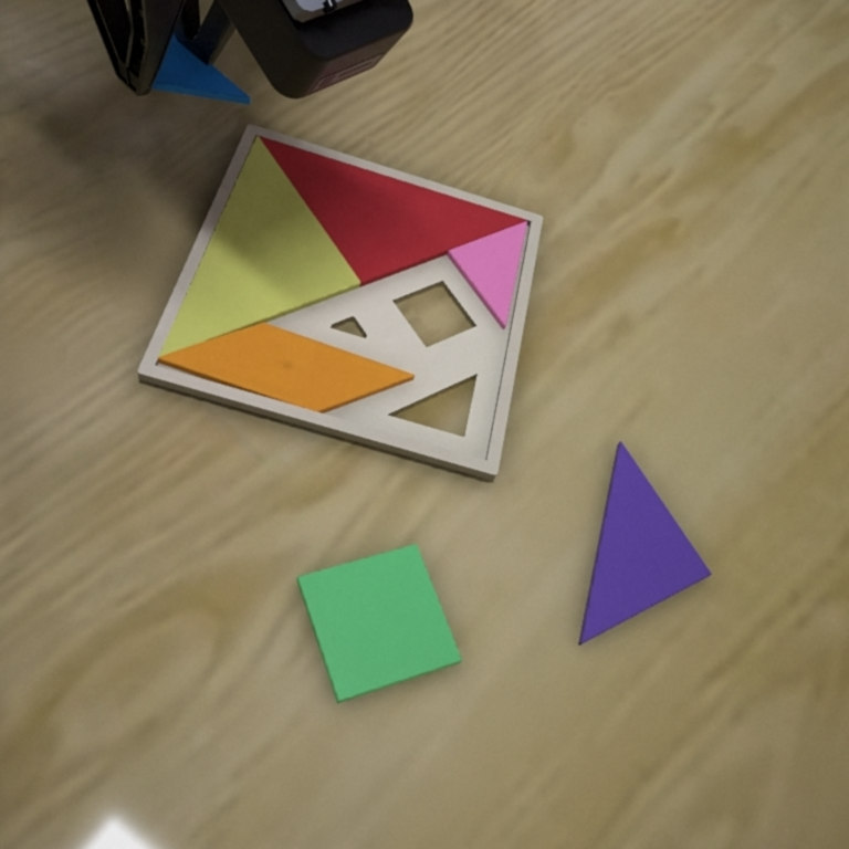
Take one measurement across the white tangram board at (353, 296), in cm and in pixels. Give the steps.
Physical size ≈ 12.6 cm
Edges: (191, 250), (520, 344)
Apparent size = √((520 - 191)² + (344 - 250)²) = 342 px
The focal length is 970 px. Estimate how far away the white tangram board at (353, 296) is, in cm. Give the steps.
Depth = focal length × physical size / apparent size = 970 × 12.6 / 342 = 35.7 cm
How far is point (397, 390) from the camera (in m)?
0.35
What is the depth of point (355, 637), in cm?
29.8
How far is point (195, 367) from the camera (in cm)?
33.1
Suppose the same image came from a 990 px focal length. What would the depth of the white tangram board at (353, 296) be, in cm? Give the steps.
Depth = focal length × physical size / apparent size = 990 × 12.6 / 342 = 36.5 cm
